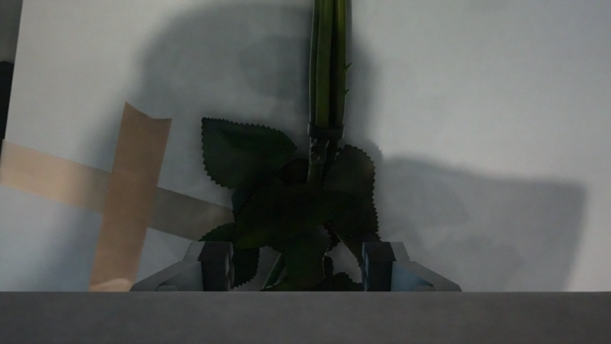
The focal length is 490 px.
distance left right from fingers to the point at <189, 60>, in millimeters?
Left 52 millimeters
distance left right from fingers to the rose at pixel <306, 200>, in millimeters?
Right 3 millimeters
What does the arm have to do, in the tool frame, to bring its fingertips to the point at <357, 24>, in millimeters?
Right 27 millimeters / up 82 millimeters / forward 72 millimeters
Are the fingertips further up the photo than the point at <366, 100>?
No
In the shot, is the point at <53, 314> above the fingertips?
No
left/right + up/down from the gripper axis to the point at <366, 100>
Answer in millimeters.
Right 33 millimeters / up 46 millimeters
